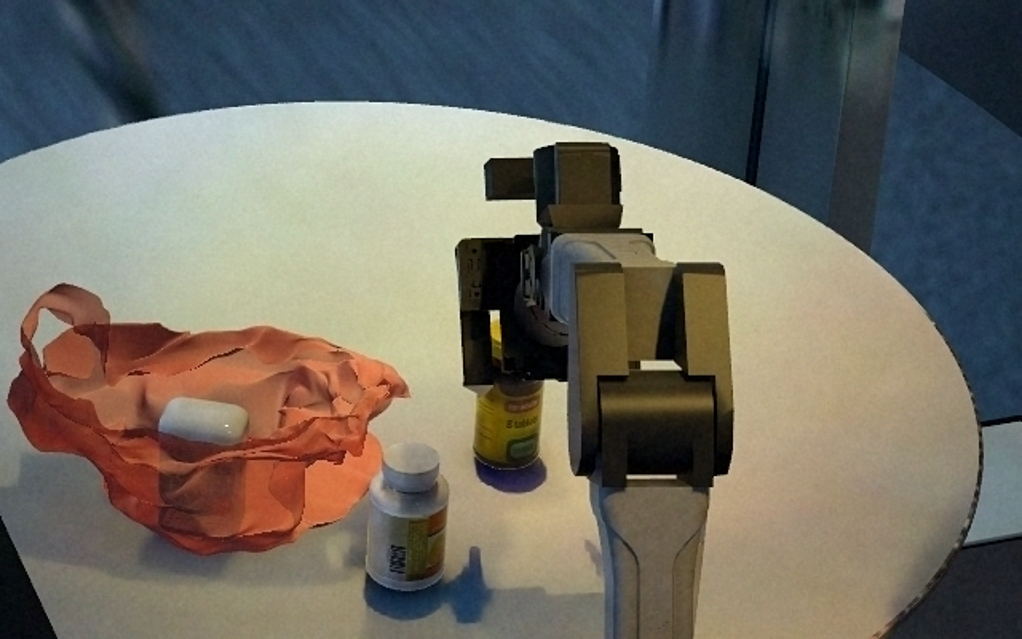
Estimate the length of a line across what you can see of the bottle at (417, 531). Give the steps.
Real size ≈ 5.6 cm
Edge pixels: (367, 529), (447, 533)
Size in the image = √((447 - 367)² + (533 - 529)²) = 80 px
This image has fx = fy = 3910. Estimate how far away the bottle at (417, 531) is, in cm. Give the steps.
Distance from the camera = focal length · real size / size in the image = 3910 · 5.6 / 80 = 273.7 cm
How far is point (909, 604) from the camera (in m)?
2.764
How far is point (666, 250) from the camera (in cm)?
316.2
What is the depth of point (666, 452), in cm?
227.2
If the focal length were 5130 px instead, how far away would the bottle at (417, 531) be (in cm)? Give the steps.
Distance from the camera = focal length · real size / size in the image = 5130 · 5.6 / 80 = 359.1 cm
